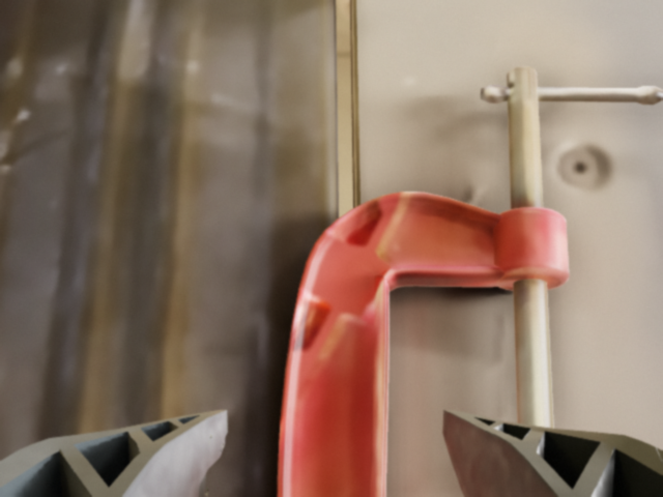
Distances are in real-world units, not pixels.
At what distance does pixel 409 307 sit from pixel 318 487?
2.07 inches

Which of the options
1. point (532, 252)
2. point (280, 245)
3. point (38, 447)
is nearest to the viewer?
point (38, 447)

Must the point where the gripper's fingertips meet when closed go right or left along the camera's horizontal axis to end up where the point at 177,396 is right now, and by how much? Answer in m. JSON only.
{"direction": "left", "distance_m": 0.041}

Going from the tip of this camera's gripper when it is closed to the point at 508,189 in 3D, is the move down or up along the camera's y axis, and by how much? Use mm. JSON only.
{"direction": "up", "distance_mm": 48}

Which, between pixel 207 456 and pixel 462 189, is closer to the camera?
pixel 207 456

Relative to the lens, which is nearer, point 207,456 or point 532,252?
point 207,456

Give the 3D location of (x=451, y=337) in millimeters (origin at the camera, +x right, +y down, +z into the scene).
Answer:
(32, 24, 179)

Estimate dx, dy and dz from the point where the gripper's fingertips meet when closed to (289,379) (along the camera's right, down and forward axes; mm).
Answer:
(-11, 1, 45)

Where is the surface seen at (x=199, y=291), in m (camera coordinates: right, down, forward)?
(-0.037, 0.012, 0.184)

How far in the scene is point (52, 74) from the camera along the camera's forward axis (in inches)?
8.12

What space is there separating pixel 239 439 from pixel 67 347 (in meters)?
0.053

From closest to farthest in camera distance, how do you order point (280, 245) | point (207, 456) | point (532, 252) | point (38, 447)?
point (38, 447) → point (207, 456) → point (532, 252) → point (280, 245)

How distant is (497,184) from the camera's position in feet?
0.633

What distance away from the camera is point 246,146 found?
0.650 feet

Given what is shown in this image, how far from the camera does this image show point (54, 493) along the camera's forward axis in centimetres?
8.1

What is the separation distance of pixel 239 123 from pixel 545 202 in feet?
0.304

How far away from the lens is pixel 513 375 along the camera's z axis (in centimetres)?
17.6

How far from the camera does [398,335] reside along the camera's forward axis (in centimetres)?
17.9

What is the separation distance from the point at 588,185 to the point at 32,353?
162 mm

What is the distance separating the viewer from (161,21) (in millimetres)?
212

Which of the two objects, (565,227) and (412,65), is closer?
(565,227)

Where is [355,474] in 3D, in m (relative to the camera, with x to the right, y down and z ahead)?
(0.006, 0.054, 0.160)

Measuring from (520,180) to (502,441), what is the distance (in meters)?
0.105

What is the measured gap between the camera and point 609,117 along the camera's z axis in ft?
0.655

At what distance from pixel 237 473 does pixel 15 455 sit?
9.8 cm

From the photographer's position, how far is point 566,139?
0.197 m

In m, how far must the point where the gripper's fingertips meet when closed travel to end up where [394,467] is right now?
0.055
